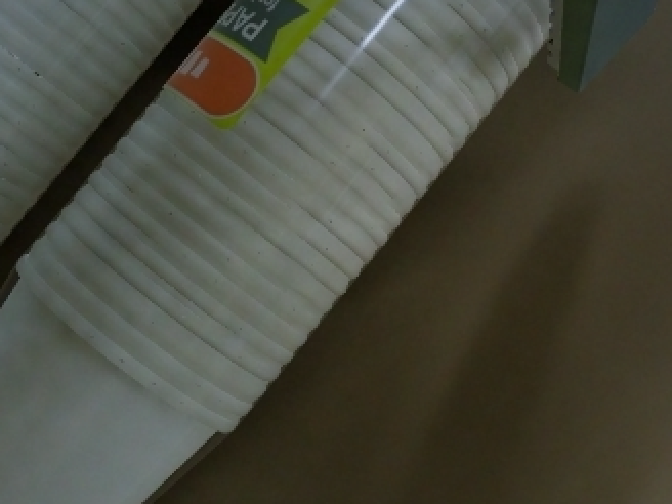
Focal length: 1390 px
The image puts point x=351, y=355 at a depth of twenty-nine centimetres.
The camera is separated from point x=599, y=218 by twenty-eight centimetres.
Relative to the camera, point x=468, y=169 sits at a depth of twenty-nine centimetres.
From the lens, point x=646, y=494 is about twenty-six centimetres away.
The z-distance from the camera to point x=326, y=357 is twenty-nine centimetres.
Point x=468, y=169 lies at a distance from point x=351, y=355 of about five centimetres.
